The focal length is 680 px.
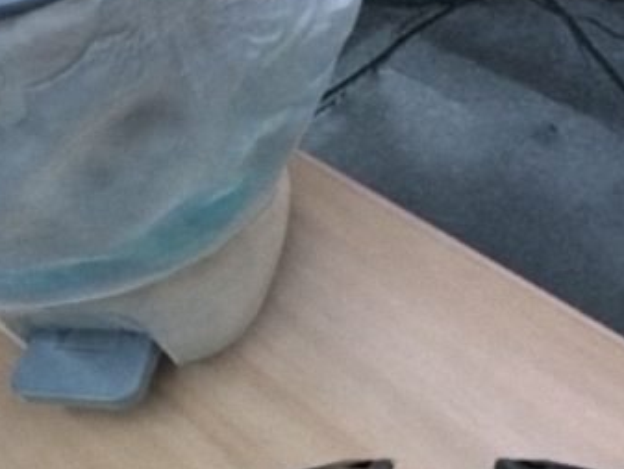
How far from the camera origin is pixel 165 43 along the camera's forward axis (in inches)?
9.36

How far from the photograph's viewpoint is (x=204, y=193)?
28.6cm

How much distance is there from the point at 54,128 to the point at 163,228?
6.9 centimetres

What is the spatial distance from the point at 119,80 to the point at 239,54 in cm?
4.8

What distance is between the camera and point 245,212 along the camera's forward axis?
0.310 metres

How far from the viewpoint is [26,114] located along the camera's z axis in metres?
0.229

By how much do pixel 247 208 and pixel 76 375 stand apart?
0.450ft

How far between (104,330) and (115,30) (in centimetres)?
20.8

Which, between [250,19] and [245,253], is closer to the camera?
[250,19]

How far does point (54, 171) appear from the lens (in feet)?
0.786

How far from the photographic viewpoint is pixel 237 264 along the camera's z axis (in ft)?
1.189

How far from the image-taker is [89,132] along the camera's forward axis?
0.234 meters

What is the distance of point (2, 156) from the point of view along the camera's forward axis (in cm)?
23.4

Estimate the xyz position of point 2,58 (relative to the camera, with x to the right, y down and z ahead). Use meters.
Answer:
(-0.088, -0.051, 0.211)

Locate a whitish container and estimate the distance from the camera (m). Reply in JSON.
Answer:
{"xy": [184, 49], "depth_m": 0.244}

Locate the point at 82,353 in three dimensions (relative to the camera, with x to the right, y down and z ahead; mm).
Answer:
(-118, 63, 378)
